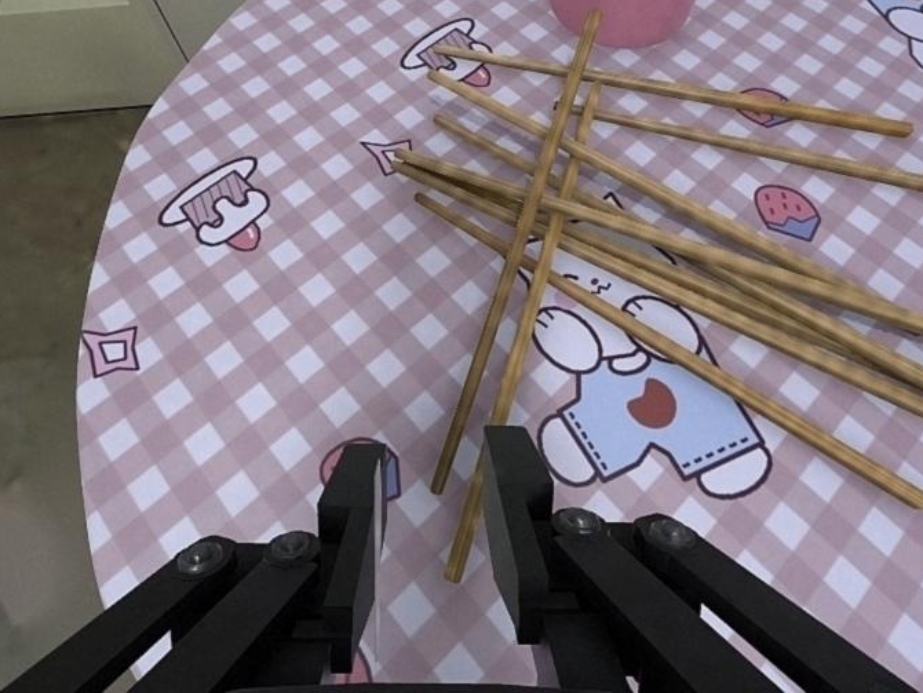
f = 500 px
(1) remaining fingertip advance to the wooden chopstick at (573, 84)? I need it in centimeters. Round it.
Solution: Something like 16 centimeters.
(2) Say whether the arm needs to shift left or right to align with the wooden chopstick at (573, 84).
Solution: Right for the wooden chopstick at (573, 84).
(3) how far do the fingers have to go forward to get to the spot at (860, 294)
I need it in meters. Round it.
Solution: About 0.13 meters, forward only.
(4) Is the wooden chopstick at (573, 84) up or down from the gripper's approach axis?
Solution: Go up.
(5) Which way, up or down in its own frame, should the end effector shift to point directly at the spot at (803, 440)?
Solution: The gripper should go down.
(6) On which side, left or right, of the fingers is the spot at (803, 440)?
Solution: Right, I think.
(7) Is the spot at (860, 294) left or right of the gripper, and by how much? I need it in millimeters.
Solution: Roughly 186 millimeters right.
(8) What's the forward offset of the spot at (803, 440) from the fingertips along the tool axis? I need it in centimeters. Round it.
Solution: 10 centimeters in the pointing direction.
